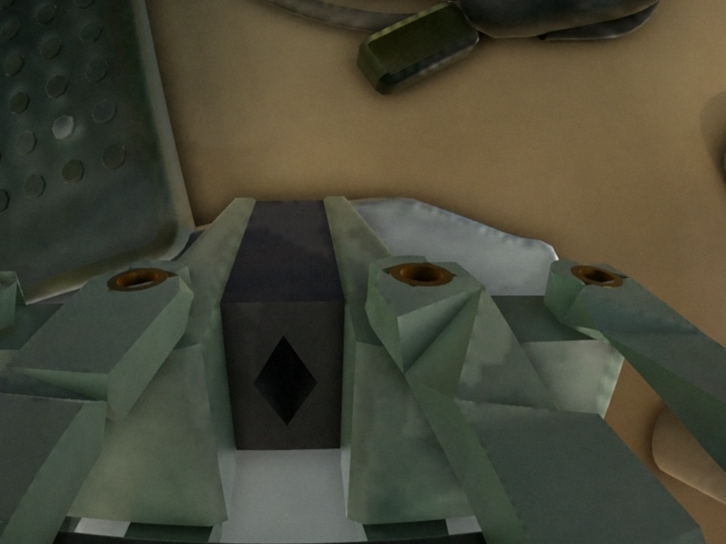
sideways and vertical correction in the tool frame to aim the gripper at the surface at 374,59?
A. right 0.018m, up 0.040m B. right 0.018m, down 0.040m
A

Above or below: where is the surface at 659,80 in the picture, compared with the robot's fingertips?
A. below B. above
B

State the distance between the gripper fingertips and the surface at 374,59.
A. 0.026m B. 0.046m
B

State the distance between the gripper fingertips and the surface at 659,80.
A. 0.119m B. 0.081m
A

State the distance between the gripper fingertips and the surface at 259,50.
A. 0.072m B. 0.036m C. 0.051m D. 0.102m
C

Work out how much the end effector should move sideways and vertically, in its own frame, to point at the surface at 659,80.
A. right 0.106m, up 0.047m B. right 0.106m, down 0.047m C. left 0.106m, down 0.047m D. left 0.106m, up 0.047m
A

